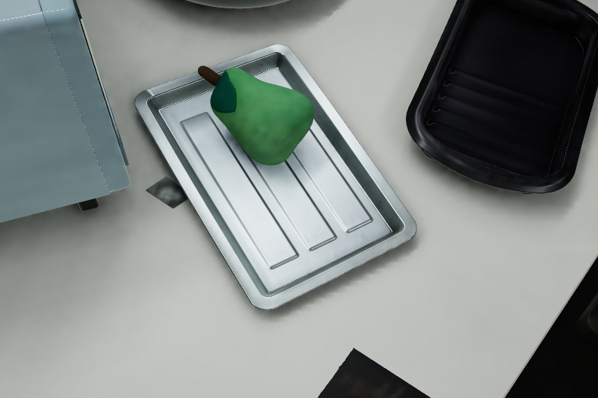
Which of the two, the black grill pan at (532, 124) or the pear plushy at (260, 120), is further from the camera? The black grill pan.
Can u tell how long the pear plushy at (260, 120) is Around 8.1 cm.
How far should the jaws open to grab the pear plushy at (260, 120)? Around 5.2 cm.
